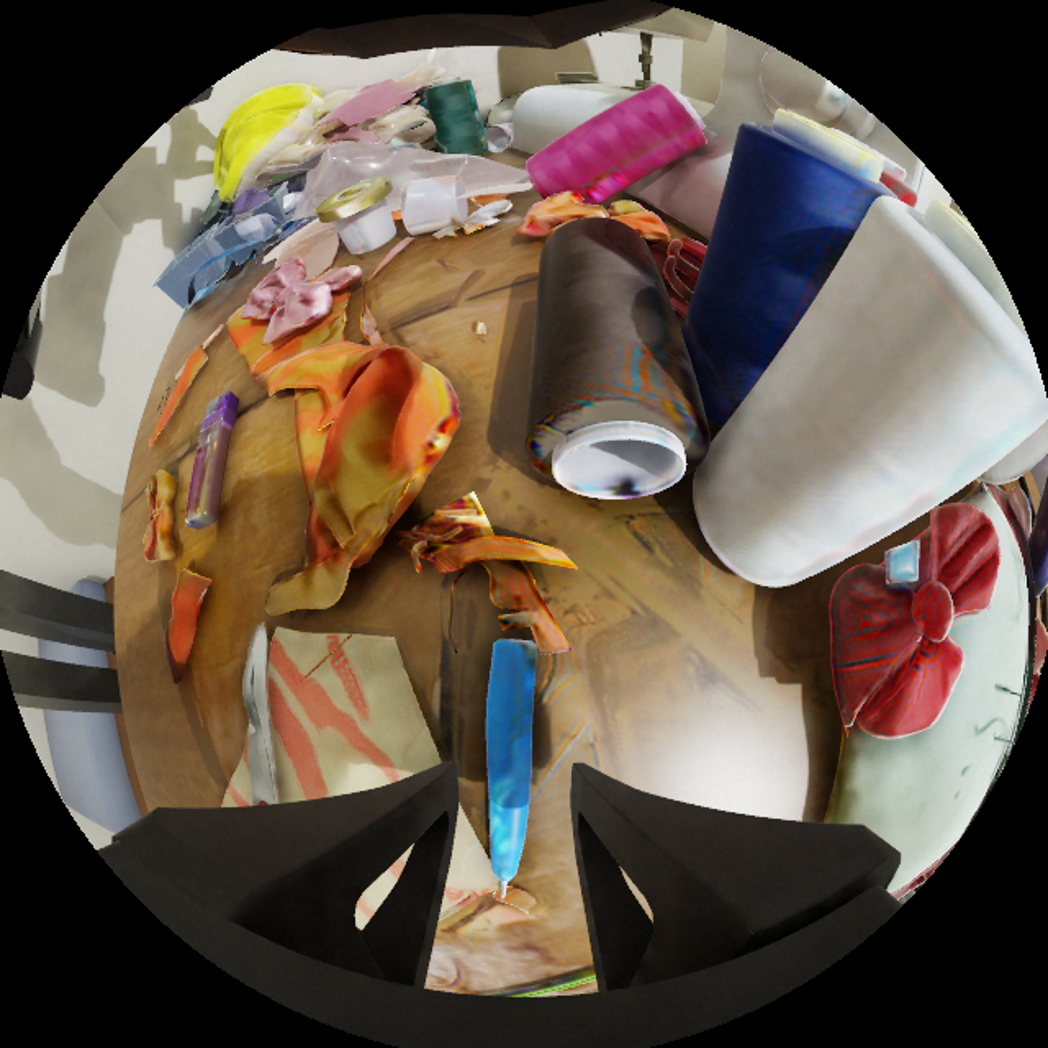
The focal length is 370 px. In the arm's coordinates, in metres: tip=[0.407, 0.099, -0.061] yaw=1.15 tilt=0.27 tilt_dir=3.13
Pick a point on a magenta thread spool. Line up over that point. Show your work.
Magenta thread spool: pixel (619, 153)
Going straight down, the gripper lands at: (520, 768)
Error right in the image ≈ 0.059 m
Error up in the image ≈ 0.277 m
Image right, in the arm's axes = (cos(yaw), sin(yaw)) = (cos(1.15), sin(1.15)) = (0.408, 0.913)
Image up, in the arm's axes = (-sin(yaw), cos(yaw)) = (-0.913, 0.408)
Move = error right × image right + error up × image up = 0.059 × (0.408, 0.913) + 0.277 × (-0.913, 0.408) = (-0.229, 0.167) m
Goal = tip + move = (0.407, 0.099) + (-0.229, 0.167) = (0.178, 0.266) m
Length of the move = √((-0.229)² + 0.167²) = 0.283 m
Lined up to begin with (within 0.02 m)? 0.283 ≥ 0.02, so no
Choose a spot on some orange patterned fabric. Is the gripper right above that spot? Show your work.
Orange patterned fabric: pixel (377, 406)
Going straight down, the gripper lands at: (520, 768)
Error right in the image ≈ -0.053 m
Error up in the image ≈ 0.118 m
Image right, in the arm's axes = (cos(yaw), sin(yaw)) = (cos(1.15), sin(1.15)) = (0.408, 0.913)
Image up, in the arm's axes = (-sin(yaw), cos(yaw)) = (-0.913, 0.408)
Move = error right × image right + error up × image up = -0.053 × (0.408, 0.913) + 0.118 × (-0.913, 0.408) = (-0.129, 0.000) m
Goal = tip + move = (0.407, 0.099) + (-0.129, 0.000) = (0.278, 0.099) m
Length of the move = √((-0.129)² + 0.000²) = 0.129 m
Lined up (within 0.02 m)? 0.129 ≥ 0.02, so no
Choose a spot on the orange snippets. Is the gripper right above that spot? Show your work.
Orange snippets: pixel (452, 524)
Going straight down, the gripper lands at: (520, 768)
Error right in the image ≈ -0.025 m
Error up in the image ≈ 0.079 m
Image right, in the arm's axes = (cos(yaw), sin(yaw)) = (cos(1.15), sin(1.15)) = (0.408, 0.913)
Image up, in the arm's axes = (-sin(yaw), cos(yaw)) = (-0.913, 0.408)
Move = error right × image right + error up × image up = -0.025 × (0.408, 0.913) + 0.079 × (-0.913, 0.408) = (-0.082, 0.009) m
Goal = tip + move = (0.407, 0.099) + (-0.082, 0.009) = (0.325, 0.108) m
Length of the move = √((-0.082)² + 0.009²) = 0.082 m
Lined up (within 0.02 m)? 0.082 ≥ 0.02, so no
